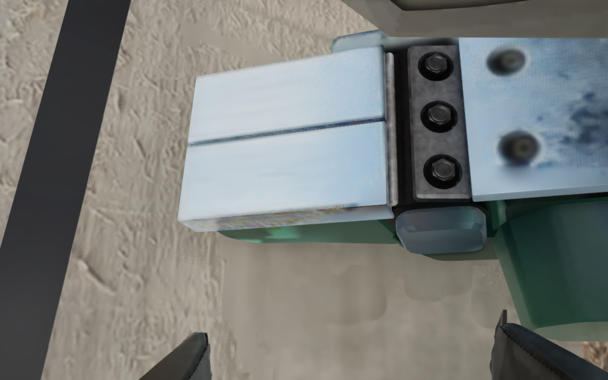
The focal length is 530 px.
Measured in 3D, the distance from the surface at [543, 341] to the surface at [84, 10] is 24.0 cm.
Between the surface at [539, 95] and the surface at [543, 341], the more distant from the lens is the surface at [539, 95].
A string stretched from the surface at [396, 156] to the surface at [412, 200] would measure 2.0 cm.
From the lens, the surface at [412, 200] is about 20.5 cm away.
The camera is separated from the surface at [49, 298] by 20.2 cm.
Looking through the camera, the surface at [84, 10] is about 25.0 cm away.
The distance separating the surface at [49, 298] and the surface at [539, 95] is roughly 19.9 cm.
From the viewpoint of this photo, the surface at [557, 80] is 19.9 cm away.
